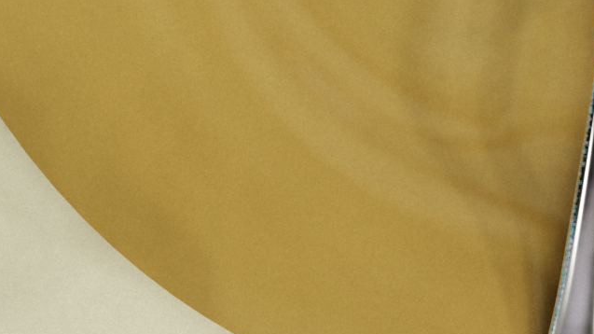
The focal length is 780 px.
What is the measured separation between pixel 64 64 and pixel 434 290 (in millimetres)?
79

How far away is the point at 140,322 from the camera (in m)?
0.182

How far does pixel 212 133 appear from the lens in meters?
0.137

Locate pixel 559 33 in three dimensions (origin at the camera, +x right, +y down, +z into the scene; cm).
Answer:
(4.9, -2.5, 14.7)

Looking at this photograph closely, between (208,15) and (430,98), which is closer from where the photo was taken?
(208,15)

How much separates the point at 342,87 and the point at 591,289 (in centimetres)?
5.9

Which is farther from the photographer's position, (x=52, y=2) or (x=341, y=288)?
(x=341, y=288)

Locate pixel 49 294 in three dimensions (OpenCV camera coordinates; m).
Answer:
(-0.057, 0.029, 0.178)

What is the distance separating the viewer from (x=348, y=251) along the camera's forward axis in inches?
5.79

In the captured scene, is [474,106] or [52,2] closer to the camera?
[52,2]

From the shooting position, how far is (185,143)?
0.448 feet

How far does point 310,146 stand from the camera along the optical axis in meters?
0.143

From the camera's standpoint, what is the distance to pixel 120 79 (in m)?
0.131

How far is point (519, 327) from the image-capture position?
0.500 ft

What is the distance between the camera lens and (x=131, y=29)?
12.9 cm

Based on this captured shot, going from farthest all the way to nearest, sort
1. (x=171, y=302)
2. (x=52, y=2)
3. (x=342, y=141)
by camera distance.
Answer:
1. (x=171, y=302)
2. (x=342, y=141)
3. (x=52, y=2)

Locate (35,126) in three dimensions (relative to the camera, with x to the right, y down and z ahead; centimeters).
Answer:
(-4.4, -0.7, 13.0)

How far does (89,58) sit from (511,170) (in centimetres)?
8.3

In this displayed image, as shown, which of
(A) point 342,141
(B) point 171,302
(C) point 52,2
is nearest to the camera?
(C) point 52,2

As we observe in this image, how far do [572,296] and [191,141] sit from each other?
0.075 m

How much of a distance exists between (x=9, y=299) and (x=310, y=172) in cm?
8.3

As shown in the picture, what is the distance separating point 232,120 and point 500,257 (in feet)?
0.190

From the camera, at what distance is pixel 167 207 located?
0.455ft
